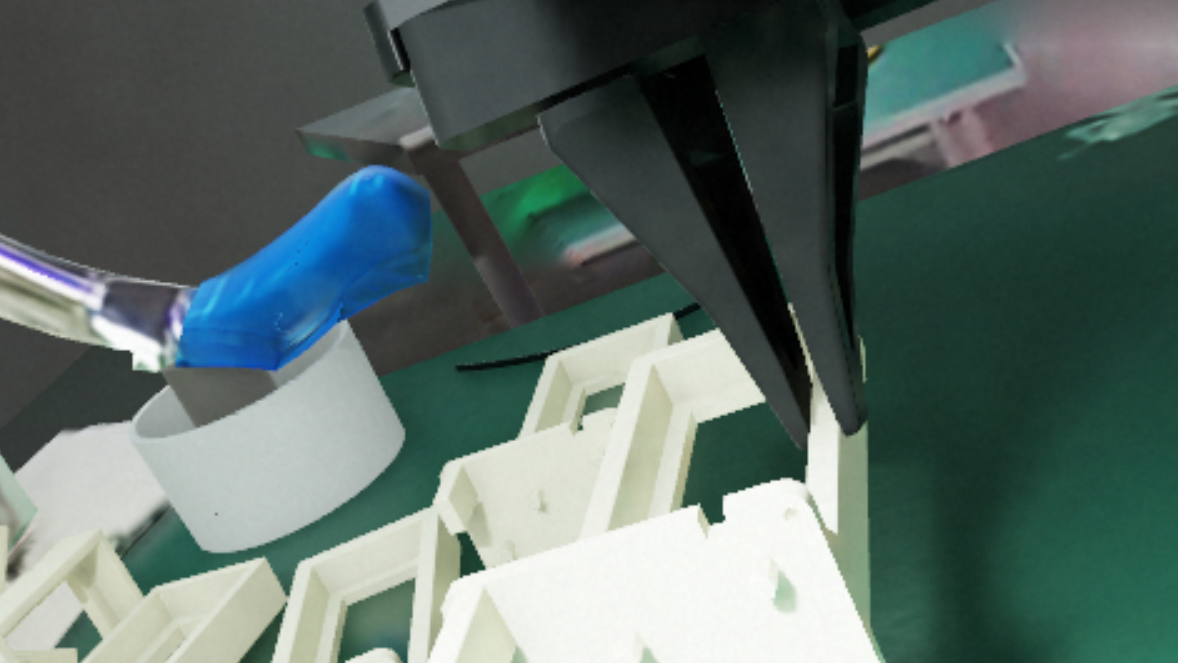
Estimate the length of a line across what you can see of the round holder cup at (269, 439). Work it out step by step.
Actual span ~ 9.2 cm
Opposite edges: (165, 491), (380, 384)
Span in the image = sqrt((380 - 165)**2 + (491 - 384)**2) = 240 px
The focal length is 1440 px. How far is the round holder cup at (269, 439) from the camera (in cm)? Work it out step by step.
Distance = focal length * actual span / span in the image = 1440 * 9.2 / 240 = 55.2 cm
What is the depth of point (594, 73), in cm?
24.2
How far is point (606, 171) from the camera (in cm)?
24.9
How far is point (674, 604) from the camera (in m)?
0.214
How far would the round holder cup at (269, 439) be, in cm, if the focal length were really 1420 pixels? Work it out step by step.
Distance = focal length * actual span / span in the image = 1420 * 9.2 / 240 = 54.4 cm
